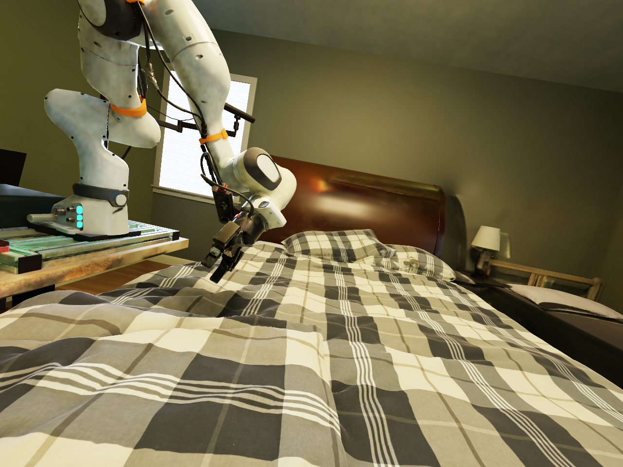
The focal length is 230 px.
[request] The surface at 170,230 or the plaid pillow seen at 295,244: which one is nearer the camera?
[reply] surface at 170,230
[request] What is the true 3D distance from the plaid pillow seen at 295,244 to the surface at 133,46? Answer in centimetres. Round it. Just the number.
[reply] 119
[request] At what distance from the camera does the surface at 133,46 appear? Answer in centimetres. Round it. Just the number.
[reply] 56
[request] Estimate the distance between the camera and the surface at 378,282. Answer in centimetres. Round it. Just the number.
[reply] 122
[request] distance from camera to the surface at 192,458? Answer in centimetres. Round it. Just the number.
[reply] 25
